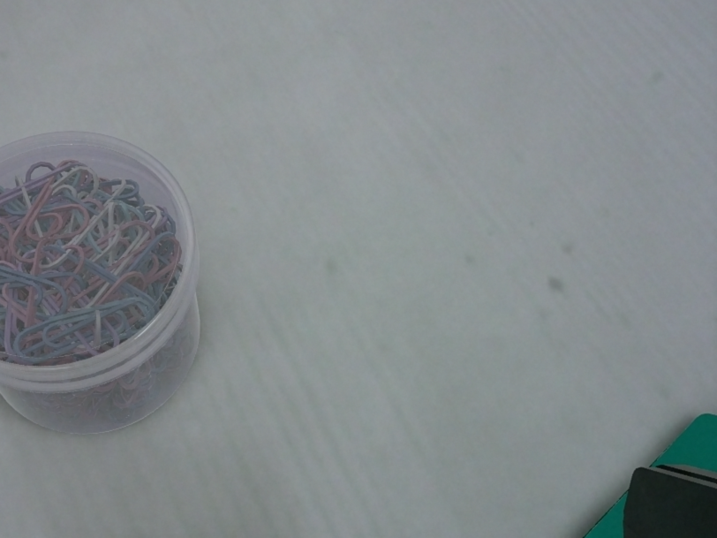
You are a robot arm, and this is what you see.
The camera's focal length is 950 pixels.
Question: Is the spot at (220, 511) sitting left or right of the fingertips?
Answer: Left.

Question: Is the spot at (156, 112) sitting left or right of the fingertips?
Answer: Left.

